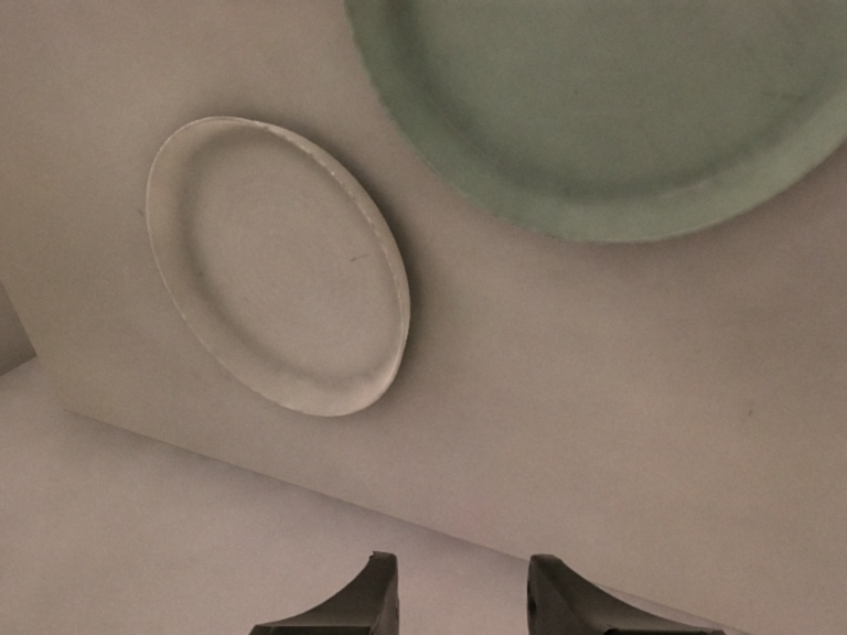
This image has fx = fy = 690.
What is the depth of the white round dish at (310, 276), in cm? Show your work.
Actual size ≈ 18.5 cm
Edge pixels: (179, 128), (380, 396)
Size in pixels = √((380 − 179)² + (396 − 128)²) = 335 px
Depth = focal length × actual size ÷ size in pixels = 690 × 18.5 ÷ 335 = 38.1 cm
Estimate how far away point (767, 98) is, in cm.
22.0
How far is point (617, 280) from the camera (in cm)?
30.7
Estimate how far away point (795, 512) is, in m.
0.317
